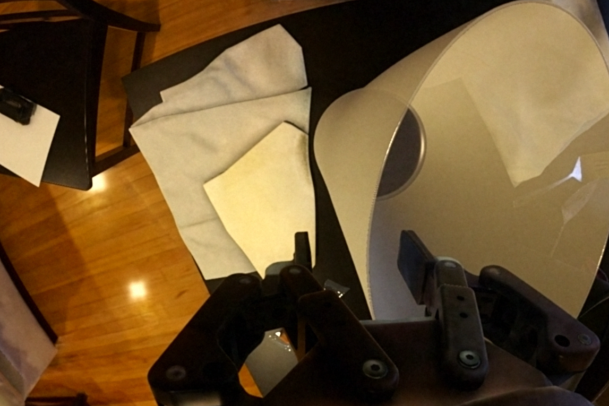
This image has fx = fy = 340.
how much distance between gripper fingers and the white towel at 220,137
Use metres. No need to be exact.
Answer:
The distance from the fingertips to the white towel at 220,137 is 0.31 m.
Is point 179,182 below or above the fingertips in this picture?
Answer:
In the picture, point 179,182 is above the fingertips.
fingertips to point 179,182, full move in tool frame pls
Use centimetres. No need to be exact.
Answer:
Using the gripper's own axes, the move from the fingertips to point 179,182 is 18 cm to the left, 4 cm down and 26 cm forward.
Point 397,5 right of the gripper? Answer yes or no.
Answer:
Yes.
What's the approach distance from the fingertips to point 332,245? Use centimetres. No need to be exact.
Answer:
Only counting the approach direction, point 332,245 is forward of the fingertip plane by 30 cm.
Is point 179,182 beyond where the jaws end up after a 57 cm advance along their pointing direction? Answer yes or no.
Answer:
No.
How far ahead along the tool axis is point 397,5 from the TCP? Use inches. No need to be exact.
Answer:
Depth-wise, along the approach, point 397,5 lies in front of the fingers by 12 in.
